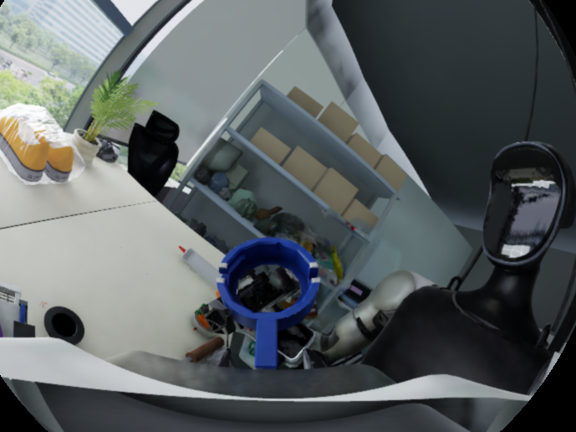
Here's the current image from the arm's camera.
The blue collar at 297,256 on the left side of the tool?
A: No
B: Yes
A: No
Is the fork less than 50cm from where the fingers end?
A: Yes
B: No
A: Yes
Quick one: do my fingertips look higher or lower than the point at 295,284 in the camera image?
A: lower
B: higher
A: lower
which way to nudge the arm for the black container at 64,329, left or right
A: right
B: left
B: left
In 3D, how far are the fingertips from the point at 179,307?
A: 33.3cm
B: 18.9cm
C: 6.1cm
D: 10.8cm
A: 33.3cm
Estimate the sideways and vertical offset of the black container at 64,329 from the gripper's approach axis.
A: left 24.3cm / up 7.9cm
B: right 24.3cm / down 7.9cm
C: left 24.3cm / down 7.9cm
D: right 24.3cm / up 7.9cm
C: left 24.3cm / down 7.9cm
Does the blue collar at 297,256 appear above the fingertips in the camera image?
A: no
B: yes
B: yes
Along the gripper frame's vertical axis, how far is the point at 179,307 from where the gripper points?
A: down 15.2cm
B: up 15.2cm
A: down 15.2cm
